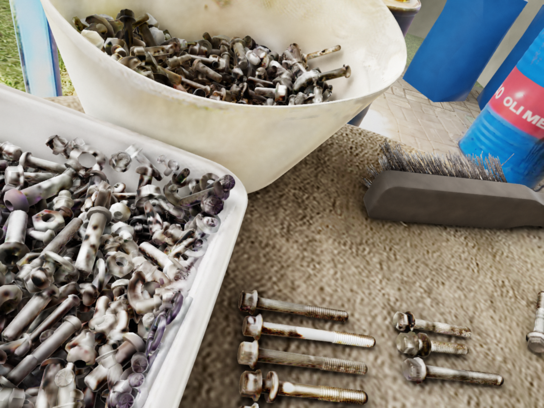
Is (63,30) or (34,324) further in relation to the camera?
(63,30)

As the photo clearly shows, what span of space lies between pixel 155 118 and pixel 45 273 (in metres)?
0.074

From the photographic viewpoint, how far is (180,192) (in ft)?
0.548

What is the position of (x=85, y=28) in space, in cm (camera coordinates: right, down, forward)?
(-9.4, -8.9, 19.0)

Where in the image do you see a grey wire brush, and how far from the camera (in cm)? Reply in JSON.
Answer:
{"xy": [504, 210], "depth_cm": 24.7}

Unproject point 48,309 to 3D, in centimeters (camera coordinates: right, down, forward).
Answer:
(-6.9, 3.2, 11.6)

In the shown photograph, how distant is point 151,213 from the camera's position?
151 mm

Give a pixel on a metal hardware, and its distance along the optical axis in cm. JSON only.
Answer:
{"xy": [83, 358], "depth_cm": 10.2}

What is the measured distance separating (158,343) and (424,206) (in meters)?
0.186

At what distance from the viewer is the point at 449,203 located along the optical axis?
235 mm

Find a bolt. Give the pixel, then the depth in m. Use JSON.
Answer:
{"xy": [177, 60], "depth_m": 0.215}

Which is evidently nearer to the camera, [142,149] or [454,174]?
[142,149]

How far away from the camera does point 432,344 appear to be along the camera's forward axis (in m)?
0.176

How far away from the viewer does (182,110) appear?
147mm

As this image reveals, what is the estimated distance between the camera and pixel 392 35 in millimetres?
202

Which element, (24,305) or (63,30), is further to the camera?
(63,30)

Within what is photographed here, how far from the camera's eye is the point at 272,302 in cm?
16.8

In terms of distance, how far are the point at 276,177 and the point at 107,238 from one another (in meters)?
0.105

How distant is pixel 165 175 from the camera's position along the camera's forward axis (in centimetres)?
16.1
